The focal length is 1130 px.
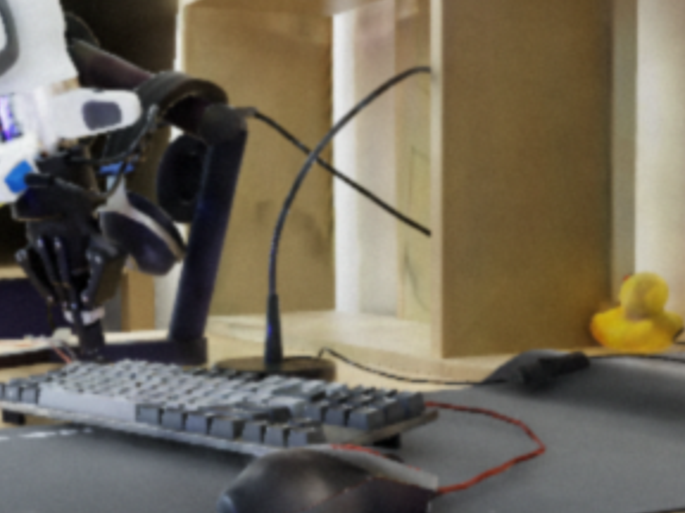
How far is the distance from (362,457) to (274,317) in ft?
1.644

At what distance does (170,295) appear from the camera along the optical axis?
2392 millimetres

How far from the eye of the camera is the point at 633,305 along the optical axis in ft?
3.883

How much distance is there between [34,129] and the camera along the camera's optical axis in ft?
2.839

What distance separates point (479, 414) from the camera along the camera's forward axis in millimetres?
895

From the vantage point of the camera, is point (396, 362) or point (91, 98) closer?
point (91, 98)

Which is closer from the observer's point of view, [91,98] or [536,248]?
[91,98]

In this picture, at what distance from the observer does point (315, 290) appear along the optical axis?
1765 mm

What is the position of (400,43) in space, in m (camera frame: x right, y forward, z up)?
(0.077, 1.585, 0.291)

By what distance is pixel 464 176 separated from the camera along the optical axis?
3.769 ft

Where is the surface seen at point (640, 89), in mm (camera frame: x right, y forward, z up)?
(321, 1295, 182)

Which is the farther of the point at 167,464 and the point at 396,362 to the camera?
the point at 396,362

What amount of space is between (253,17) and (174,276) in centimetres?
80.9

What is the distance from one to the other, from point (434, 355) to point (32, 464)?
0.531 meters

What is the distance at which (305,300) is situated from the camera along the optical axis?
5.762ft

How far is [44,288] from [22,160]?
6.83 inches

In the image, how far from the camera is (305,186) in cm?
175.3

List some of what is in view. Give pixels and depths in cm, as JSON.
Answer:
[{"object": "black gooseneck microphone", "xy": [293, 369], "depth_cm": 102.8}, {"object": "yellow rubber duck", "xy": [636, 307], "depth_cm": 118.4}]
